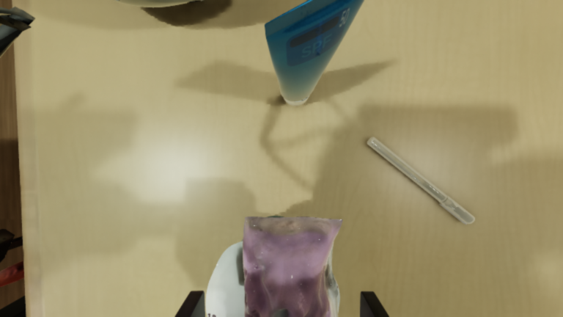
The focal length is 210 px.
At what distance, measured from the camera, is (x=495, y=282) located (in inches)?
9.49

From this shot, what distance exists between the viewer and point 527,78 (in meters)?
0.23

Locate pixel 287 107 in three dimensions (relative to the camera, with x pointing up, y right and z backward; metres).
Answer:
(0.056, 0.007, -0.233)

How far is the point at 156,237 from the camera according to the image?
0.24 meters

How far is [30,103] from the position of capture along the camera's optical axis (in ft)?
0.76

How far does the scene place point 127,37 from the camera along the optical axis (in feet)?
0.75

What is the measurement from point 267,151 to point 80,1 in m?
0.26

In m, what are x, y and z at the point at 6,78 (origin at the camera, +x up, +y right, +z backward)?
(0.372, -1.273, -0.991)

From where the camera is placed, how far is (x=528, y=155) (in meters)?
0.24

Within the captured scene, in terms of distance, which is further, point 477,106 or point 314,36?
point 477,106

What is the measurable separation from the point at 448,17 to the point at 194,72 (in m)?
0.28

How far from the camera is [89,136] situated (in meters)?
0.23

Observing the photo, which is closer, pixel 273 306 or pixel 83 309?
pixel 273 306

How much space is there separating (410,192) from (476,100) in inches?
4.85

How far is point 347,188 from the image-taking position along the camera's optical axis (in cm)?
23.7

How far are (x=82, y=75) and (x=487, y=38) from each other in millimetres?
439

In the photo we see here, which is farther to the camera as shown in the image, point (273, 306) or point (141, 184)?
point (141, 184)
